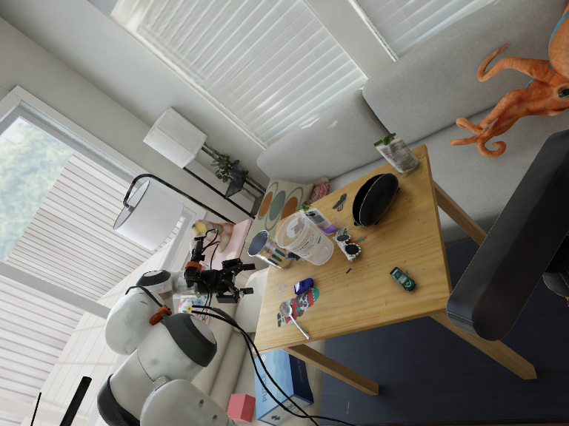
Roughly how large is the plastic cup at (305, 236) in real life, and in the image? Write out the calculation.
Actual size ≈ 16.7 cm
Edge pixels: (282, 225), (333, 251)
Apparent size = √((333 - 282)² + (251 - 225)²) = 57 px
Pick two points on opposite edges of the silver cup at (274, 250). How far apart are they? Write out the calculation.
Actual size ≈ 14.4 cm
Edge pixels: (251, 239), (291, 259)
Apparent size = √((291 - 251)² + (259 - 239)²) = 45 px
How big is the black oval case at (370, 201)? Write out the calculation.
Actual size ≈ 17.3 cm
Edge pixels: (355, 225), (390, 173)
Apparent size = √((390 - 355)² + (225 - 173)²) = 63 px
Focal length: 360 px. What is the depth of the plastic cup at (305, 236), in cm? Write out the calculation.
Distance = focal length × actual size / apparent size = 360 × 16.7 / 57 = 105.5 cm
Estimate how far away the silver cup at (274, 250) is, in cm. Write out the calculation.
Distance = focal length × actual size / apparent size = 360 × 14.4 / 45 = 115.2 cm
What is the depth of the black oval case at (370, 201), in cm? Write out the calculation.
Distance = focal length × actual size / apparent size = 360 × 17.3 / 63 = 98.9 cm
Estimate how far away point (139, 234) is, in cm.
213.2
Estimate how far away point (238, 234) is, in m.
2.52
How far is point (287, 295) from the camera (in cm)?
109.3
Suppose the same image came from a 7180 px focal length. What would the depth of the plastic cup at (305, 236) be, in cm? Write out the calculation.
Distance = focal length × actual size / apparent size = 7180 × 16.7 / 57 = 2103.6 cm
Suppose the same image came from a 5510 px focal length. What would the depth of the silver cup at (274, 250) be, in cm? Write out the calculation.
Distance = focal length × actual size / apparent size = 5510 × 14.4 / 45 = 1763.2 cm
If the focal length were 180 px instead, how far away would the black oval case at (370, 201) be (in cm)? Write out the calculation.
Distance = focal length × actual size / apparent size = 180 × 17.3 / 63 = 49.4 cm
